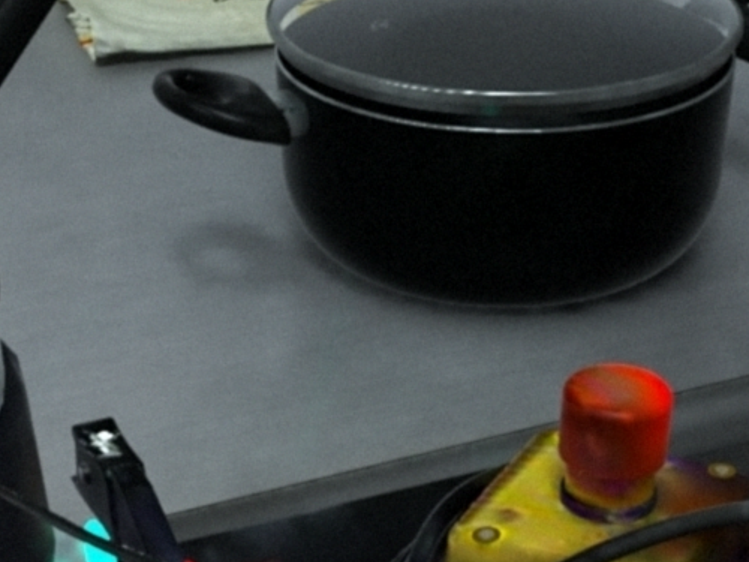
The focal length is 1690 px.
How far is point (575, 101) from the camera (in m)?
0.78
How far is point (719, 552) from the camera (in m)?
0.53
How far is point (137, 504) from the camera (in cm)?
57.7
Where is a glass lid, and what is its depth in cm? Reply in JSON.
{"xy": [439, 30], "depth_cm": 81.5}
